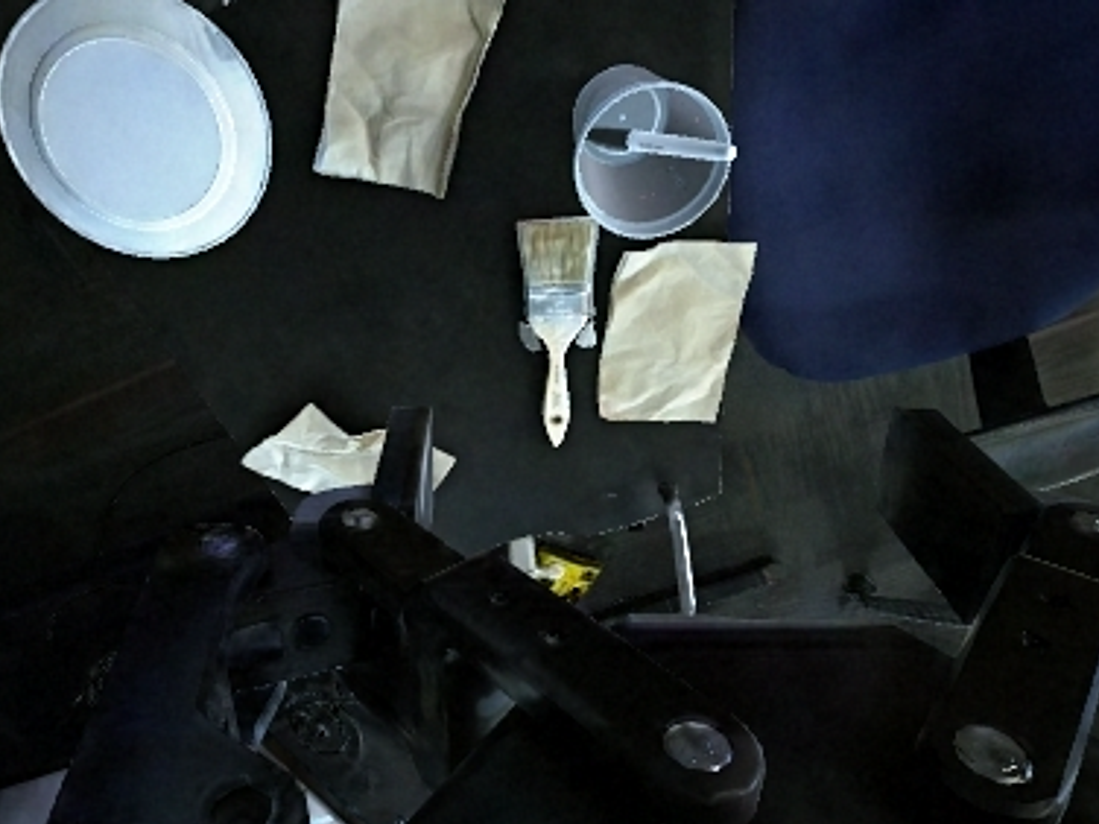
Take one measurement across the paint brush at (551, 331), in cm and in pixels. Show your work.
Physical size: about 5.7 cm
Opposite edges: (521, 331), (592, 331)
Size in pixels = 592 - 521 = 71 px
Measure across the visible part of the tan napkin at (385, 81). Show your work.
Physical size: about 9.7 cm
Opposite edges: (330, 70), (470, 99)
Size in pixels = sqrt((470 - 330)^2 + (99 - 70)^2) = 143 px
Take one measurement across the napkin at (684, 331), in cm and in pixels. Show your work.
Physical size: about 10.5 cm
Opposite edges: (608, 320), (733, 339)
Size in pixels = sqrt((733 - 608)^2 + (339 - 320)^2) = 126 px
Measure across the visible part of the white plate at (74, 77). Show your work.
Physical size: about 19.1 cm
Opposite edges: (0, 128), (271, 128)
Size in pixels = 271 - 0 = 271 px
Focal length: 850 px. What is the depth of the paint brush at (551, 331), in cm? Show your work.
Depth = focal length * physical size / size in pixels = 850 * 5.7 / 71 = 68.2 cm
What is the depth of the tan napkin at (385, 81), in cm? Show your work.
Depth = focal length * physical size / size in pixels = 850 * 9.7 / 143 = 57.7 cm
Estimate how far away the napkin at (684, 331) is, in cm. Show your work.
Depth = focal length * physical size / size in pixels = 850 * 10.5 / 126 = 70.8 cm
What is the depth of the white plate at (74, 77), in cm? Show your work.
Depth = focal length * physical size / size in pixels = 850 * 19.1 / 271 = 59.9 cm
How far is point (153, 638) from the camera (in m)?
0.097
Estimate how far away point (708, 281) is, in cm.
66.6
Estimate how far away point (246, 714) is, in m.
0.117
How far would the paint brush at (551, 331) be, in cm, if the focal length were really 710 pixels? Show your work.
Depth = focal length * physical size / size in pixels = 710 * 5.7 / 71 = 57.0 cm
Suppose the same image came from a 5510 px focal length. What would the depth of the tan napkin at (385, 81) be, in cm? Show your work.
Depth = focal length * physical size / size in pixels = 5510 * 9.7 / 143 = 373.8 cm
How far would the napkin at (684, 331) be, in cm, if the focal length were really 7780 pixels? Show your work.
Depth = focal length * physical size / size in pixels = 7780 * 10.5 / 126 = 648.3 cm
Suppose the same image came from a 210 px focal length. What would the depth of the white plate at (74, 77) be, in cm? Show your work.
Depth = focal length * physical size / size in pixels = 210 * 19.1 / 271 = 14.8 cm
